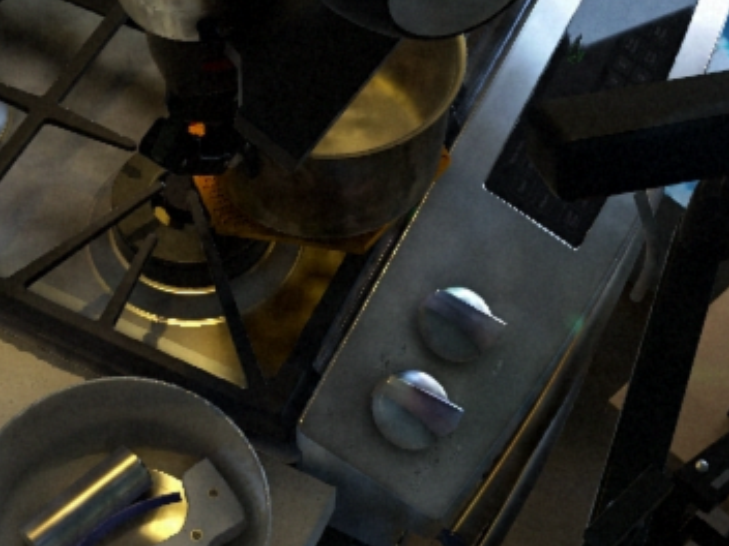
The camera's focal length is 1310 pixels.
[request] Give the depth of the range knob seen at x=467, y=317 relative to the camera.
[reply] 0.842 metres.
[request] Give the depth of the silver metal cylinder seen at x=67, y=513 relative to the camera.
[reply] 0.760 metres.
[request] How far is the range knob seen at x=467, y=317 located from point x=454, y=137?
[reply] 0.158 metres.
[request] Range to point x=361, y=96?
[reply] 0.914 metres.
